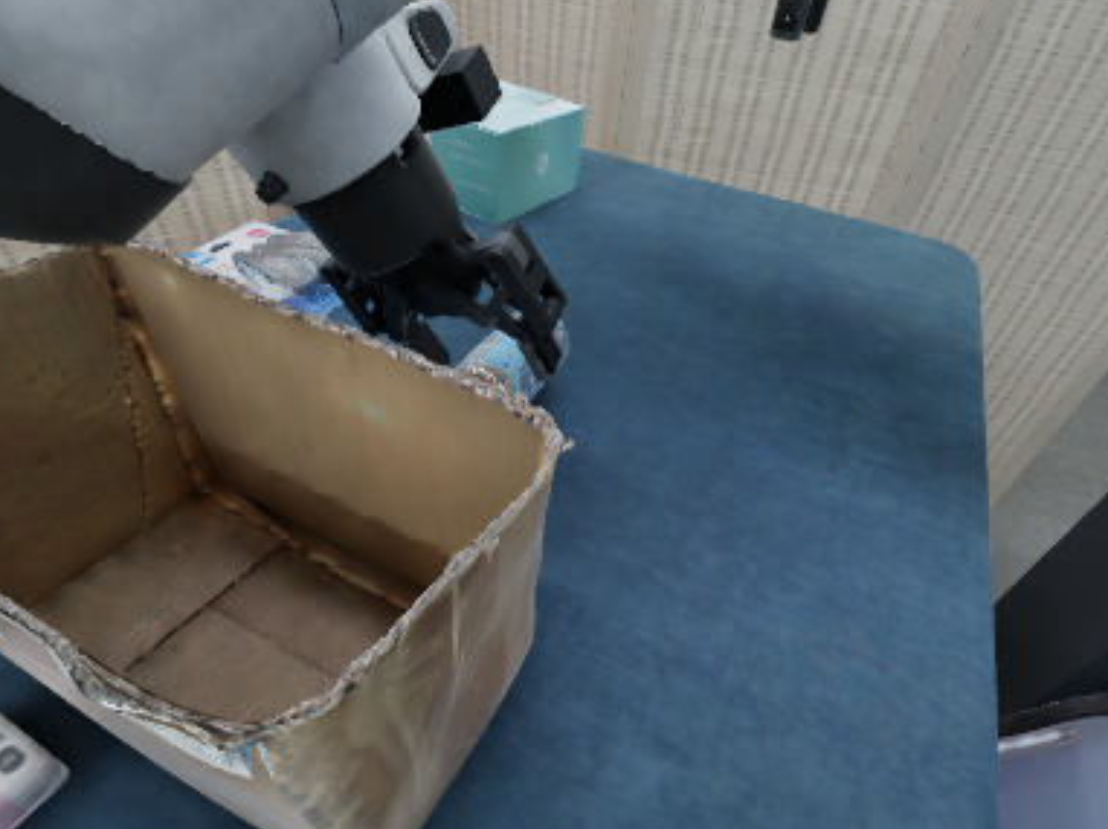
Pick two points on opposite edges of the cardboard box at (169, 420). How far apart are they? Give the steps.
True span ~ 15.3 cm
Edge pixels: (15, 663), (253, 290)
Span in pixels = sqrt((253 - 15)**2 + (663 - 290)**2) = 442 px
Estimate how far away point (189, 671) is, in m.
0.29
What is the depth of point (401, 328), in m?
0.39
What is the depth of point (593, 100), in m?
1.17
